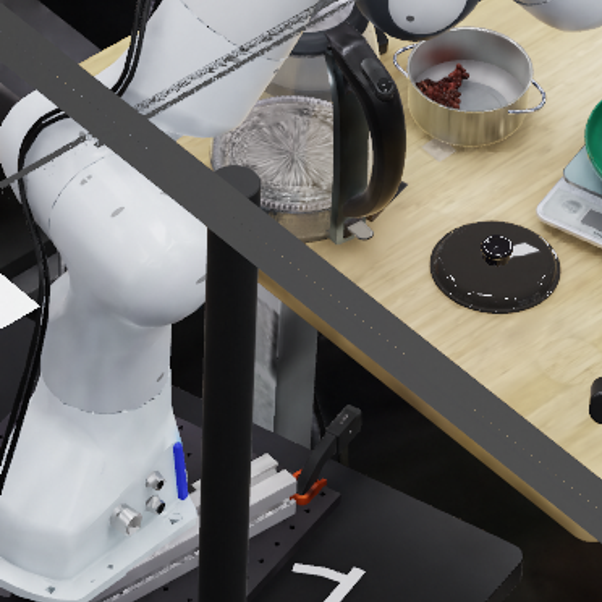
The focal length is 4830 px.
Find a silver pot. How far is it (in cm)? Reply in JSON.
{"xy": [484, 49], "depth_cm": 464.4}
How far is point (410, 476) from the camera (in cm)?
535.7
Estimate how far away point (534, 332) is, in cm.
441.9
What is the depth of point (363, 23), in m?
4.37
